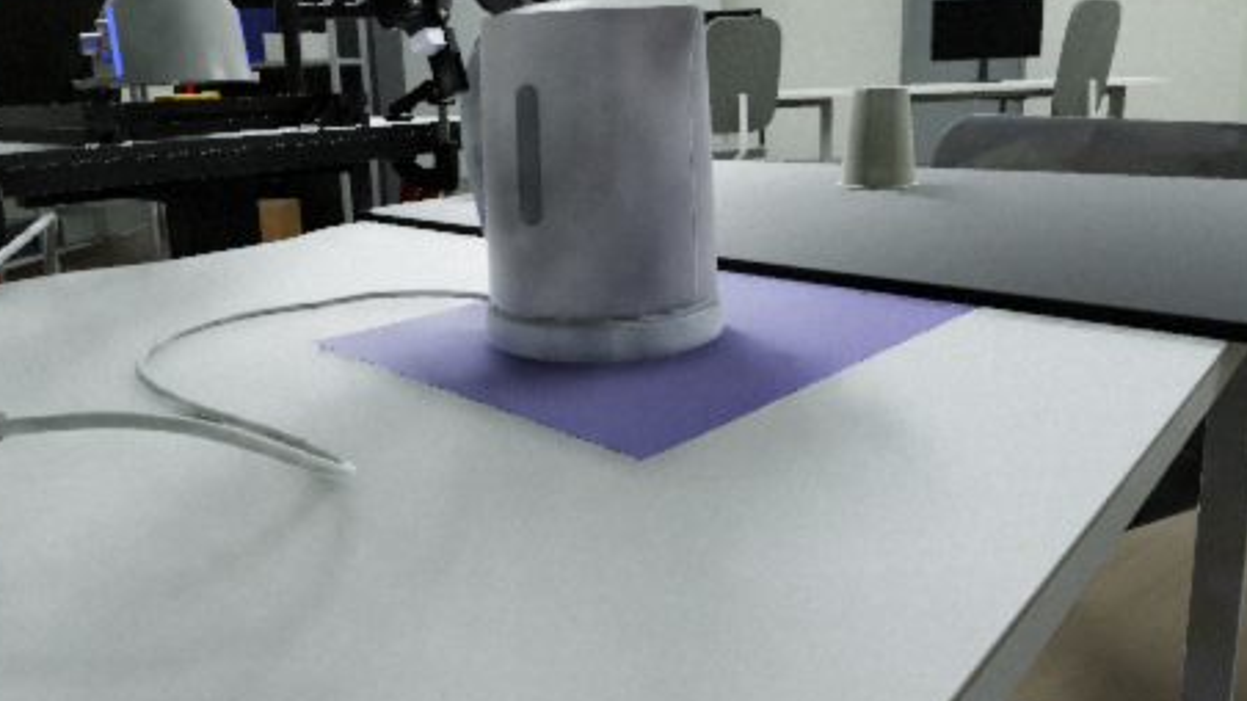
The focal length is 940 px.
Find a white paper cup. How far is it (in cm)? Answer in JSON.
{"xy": [870, 164], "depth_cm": 101.6}
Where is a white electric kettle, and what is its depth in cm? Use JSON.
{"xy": [616, 224], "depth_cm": 47.5}
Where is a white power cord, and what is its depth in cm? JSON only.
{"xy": [42, 423], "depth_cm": 27.7}
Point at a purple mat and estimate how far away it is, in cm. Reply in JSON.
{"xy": [776, 362], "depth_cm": 47.8}
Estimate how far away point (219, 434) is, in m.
0.281
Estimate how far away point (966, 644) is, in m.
0.243
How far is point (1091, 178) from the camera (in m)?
1.033
